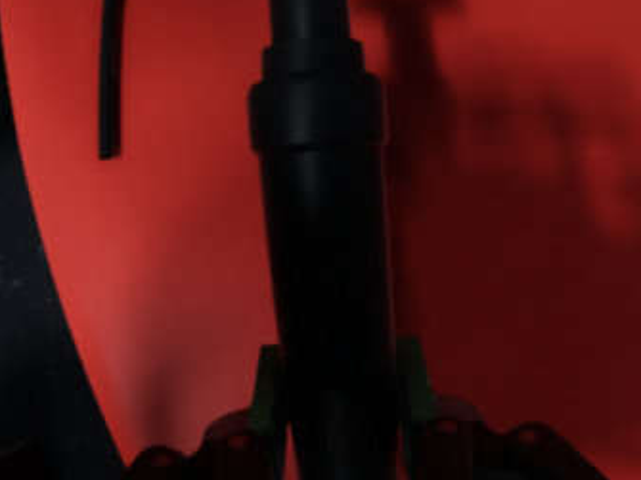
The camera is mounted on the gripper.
Which has the larger depth value, the black hand pump at pixel (343, 201) or the spot at (142, 87)?
The spot at (142, 87), by depth.
Is the distance from the camera to the spot at (425, 446) greater than the distance to the spot at (640, 180)? (Y/N)
N
please estimate depth for the spot at (261, 226)
I need it in centimeters. A rough figure will do.
Roughly 22 cm from the viewpoint.
Estimate the camera's range to the spot at (236, 272). I need it in centimeters. A rough figure will do.
Somewhere near 22 cm.
How far back from the lens is the spot at (33, 192), in centimeters? A rough figure will do.
Somewhere near 22 cm.
The spot at (471, 123) is how far from the camera, in centimeters? A rough figure will do.
The camera is 22 cm from the spot at (471, 123).
